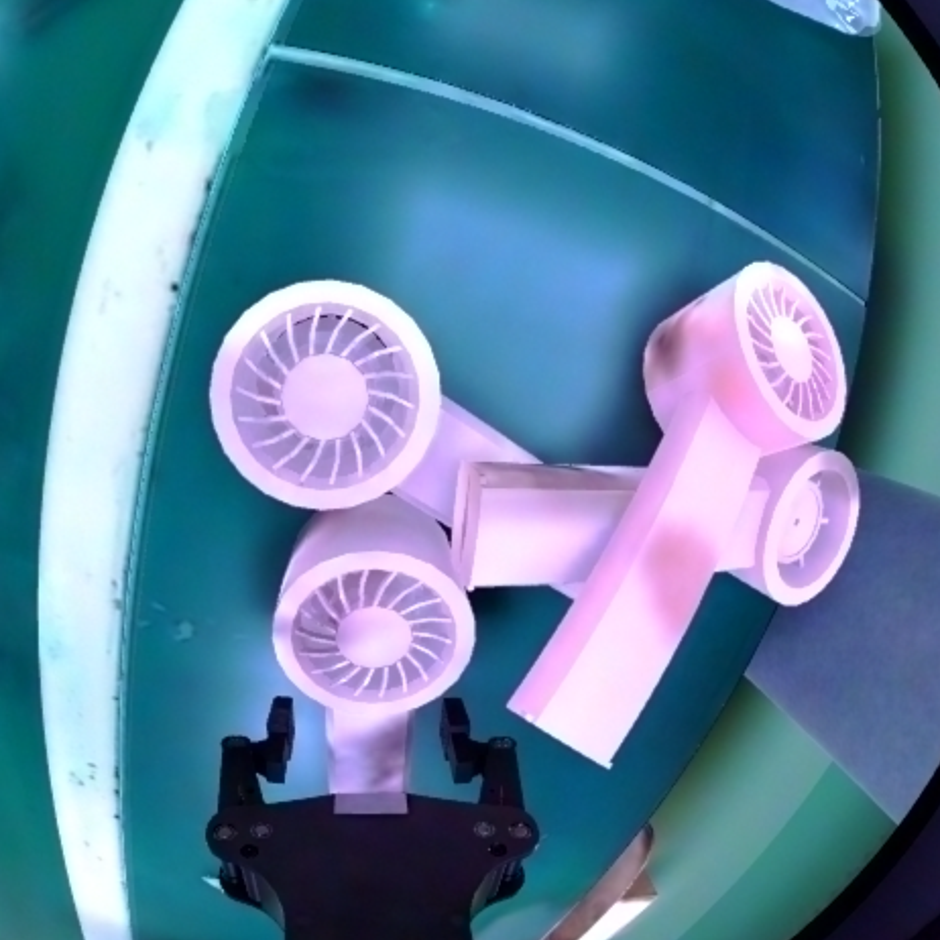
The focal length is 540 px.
What's the sideways correction so the jaws line up with point x=184, y=605? Reply in plain English. Taken left-right from the claw, point x=184, y=605 is located 7.3 cm left.
What's the sideways correction so the jaws line up with point x=11, y=88? Reply in plain English. Taken left-right from the claw, point x=11, y=88 is located 15.3 cm left.
What's the sideways correction so the jaws line up with point x=102, y=904? Reply in plain English. Taken left-right from the claw, point x=102, y=904 is located 19.8 cm left.
In the end effector's frame, where vertically is point x=102, y=904 compared with the gripper's line of pointing? Reply in plain English. The vertical component of point x=102, y=904's offset from the gripper axis, in the wrist image, is 23.2 cm down.
